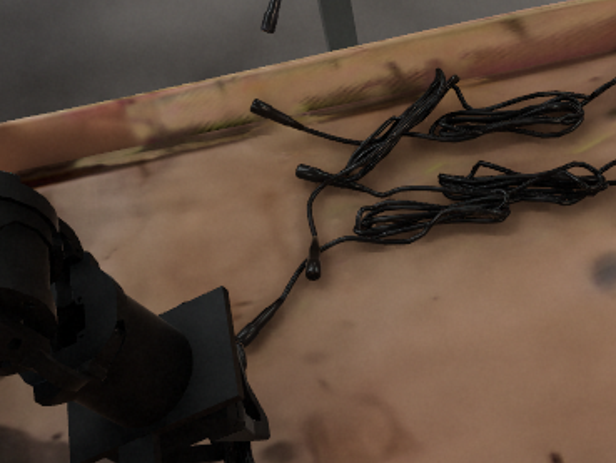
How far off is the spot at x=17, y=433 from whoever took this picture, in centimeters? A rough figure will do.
72
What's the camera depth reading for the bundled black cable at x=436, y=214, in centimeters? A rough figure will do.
75
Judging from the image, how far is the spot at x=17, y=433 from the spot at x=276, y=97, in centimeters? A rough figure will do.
31
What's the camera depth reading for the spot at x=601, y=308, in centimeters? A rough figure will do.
70
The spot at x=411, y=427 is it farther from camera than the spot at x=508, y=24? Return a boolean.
false
